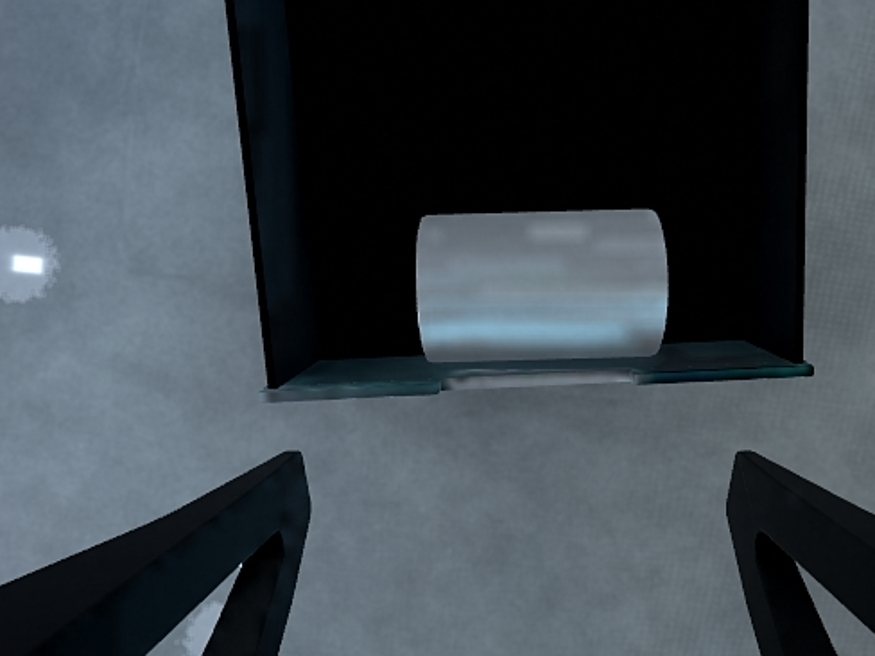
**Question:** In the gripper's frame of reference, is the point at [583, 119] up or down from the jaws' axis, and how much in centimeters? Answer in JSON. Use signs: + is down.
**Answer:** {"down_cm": -5}

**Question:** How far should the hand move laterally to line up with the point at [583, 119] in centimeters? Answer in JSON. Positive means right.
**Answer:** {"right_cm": 2}

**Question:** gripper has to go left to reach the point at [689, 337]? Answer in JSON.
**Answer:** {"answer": false}

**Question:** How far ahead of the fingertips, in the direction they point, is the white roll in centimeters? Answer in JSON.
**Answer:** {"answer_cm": 5}

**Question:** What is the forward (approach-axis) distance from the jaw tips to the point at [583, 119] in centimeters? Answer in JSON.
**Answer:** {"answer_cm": 10}

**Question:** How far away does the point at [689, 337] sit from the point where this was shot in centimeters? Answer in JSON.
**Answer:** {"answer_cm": 20}

